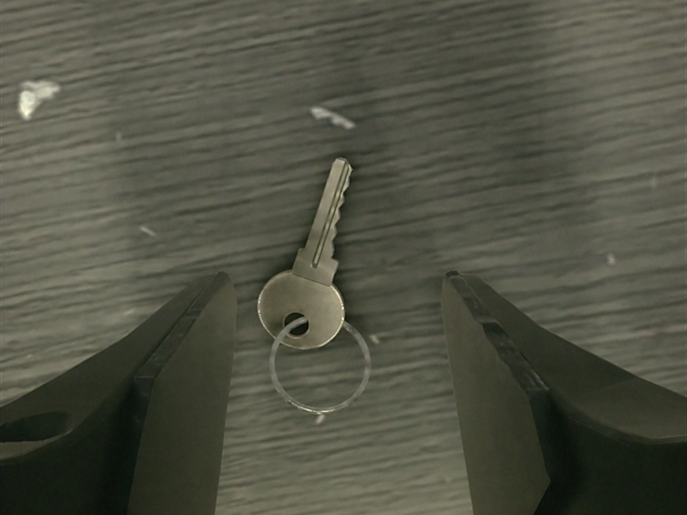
**Is the separation between the silver key at pixel <300, 296> and the camera under 30 centimetres? Reply YES or NO.**
YES.

**Is the separation between the surface at <512, 248> and the camera under 10 centimetres? Reply YES or NO.**
NO.

**Is the separation between the surface at <221, 240> and the camera under 7 centimetres? Reply YES or NO.**
NO.

**Is the separation between the surface at <527, 298> and the camera under 30 centimetres? Reply YES or NO.**
YES.

**Is the separation between the surface at <73, 332> and the camera under 20 centimetres? Reply YES or NO.**
YES.

